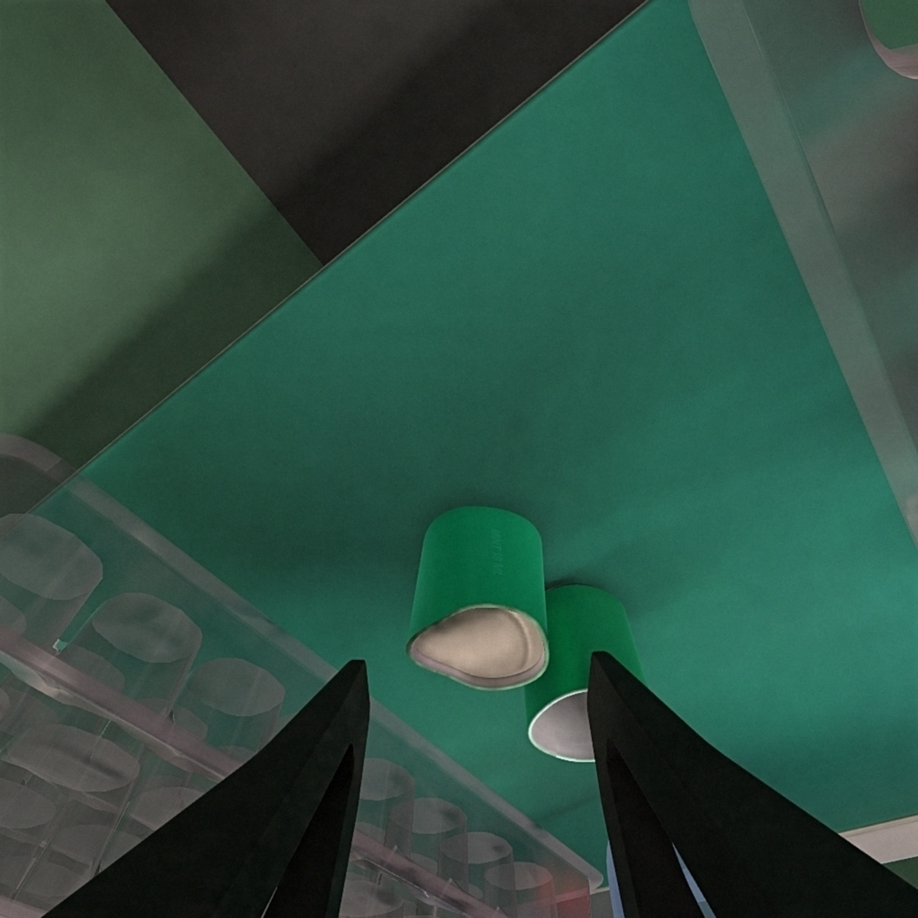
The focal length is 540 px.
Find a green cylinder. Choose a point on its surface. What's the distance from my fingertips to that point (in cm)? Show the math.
Where the fingertips would meet: pixel (477, 680), depth ≈ 10.7 cm
Green cylinder: pixel (481, 619), depth ≈ 11.2 cm
Ahead = object depth - fingertip depth = 11.2 - 10.7 = 0.5 cm
Right of the fingertips ≈ 0.1 cm
Down from the fingertips ≈ -1.1 cm
Straight-line distance = sqrt(ahead^2 + right^2 + down^2) = sqrt(0.5^2 + 0.1^2 + (-1.1)^2) = 1.2 cm
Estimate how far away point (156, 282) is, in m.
0.856
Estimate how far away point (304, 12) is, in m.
0.664
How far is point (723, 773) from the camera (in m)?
0.063
